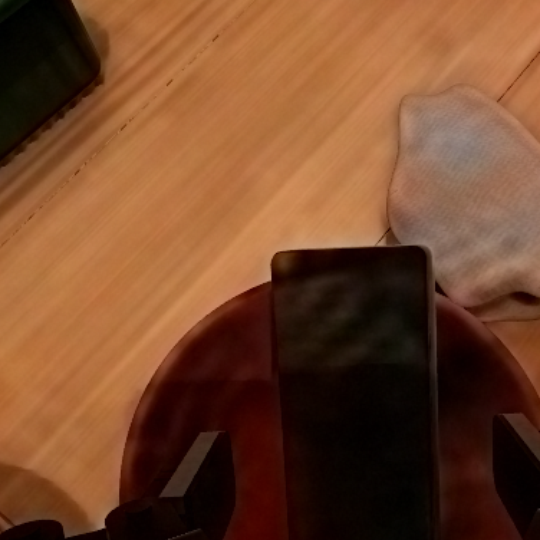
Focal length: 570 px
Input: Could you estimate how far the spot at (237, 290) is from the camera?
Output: 11.0 in
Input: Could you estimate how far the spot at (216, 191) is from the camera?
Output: 12.0 in
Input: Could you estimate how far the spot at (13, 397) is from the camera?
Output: 10.9 in
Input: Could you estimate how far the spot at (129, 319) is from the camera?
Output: 11.2 in
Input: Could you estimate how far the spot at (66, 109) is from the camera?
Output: 13.7 in
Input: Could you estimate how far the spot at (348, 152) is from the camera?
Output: 11.9 in
